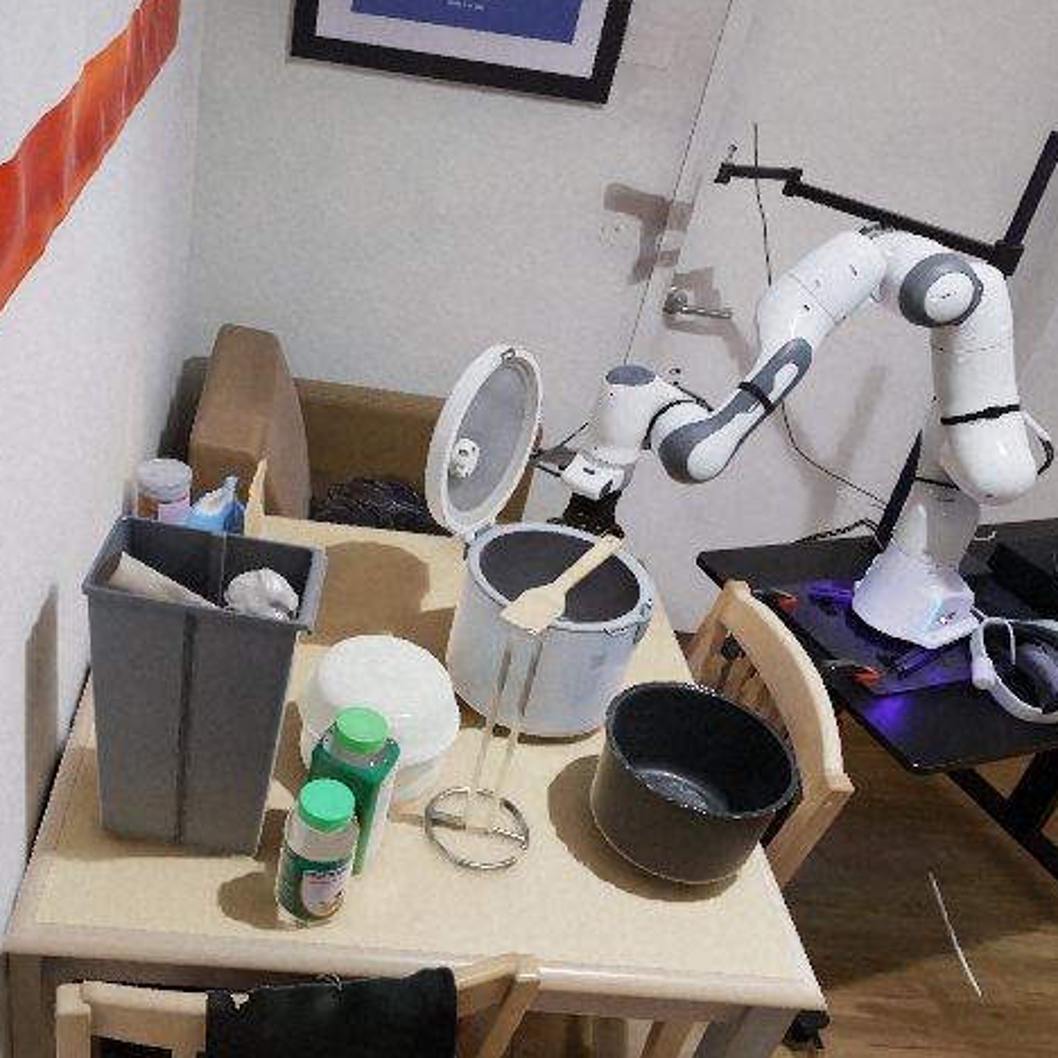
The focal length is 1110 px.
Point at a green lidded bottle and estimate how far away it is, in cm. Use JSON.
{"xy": [326, 862], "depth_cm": 116.7}
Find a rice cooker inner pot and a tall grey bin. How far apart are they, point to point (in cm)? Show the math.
Rice cooker inner pot: pixel (704, 769), depth ≈ 149.5 cm
Tall grey bin: pixel (197, 774), depth ≈ 122.1 cm
Offset in the image plane ≈ 63.7 cm
Depth offset = 149.5 - 122.1 = 27.4 cm
Straight-line distance = sqrt(offset in the image plane^2 + depth offset^2) = sqrt(63.7^2 + 27.4^2) = 69.3 cm
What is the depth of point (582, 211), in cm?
241.9
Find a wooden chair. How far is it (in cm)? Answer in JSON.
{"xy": [787, 690], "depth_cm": 162.2}
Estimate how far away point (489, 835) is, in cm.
137.9
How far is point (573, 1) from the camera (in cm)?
217.9
